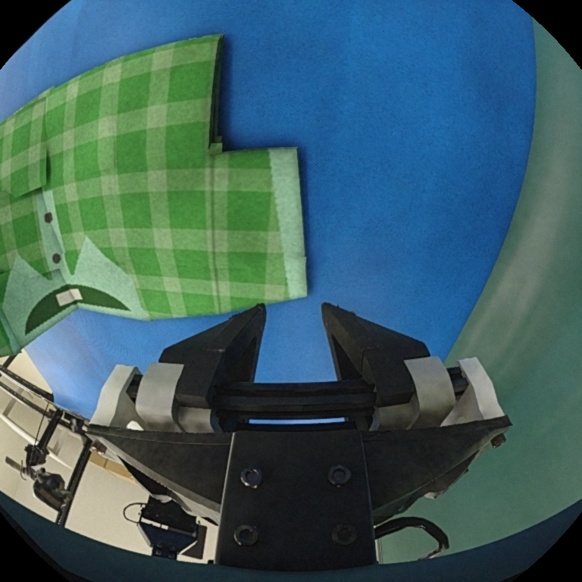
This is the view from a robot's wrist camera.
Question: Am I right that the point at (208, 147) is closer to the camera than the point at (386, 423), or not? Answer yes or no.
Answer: No

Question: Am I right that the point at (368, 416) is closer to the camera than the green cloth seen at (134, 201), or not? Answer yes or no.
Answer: Yes

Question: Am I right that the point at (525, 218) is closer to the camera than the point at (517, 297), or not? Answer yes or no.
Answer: Yes

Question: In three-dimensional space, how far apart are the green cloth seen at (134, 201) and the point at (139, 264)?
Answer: Best guess: 5.0 centimetres.

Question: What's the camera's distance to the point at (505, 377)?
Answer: 17.5 centimetres.

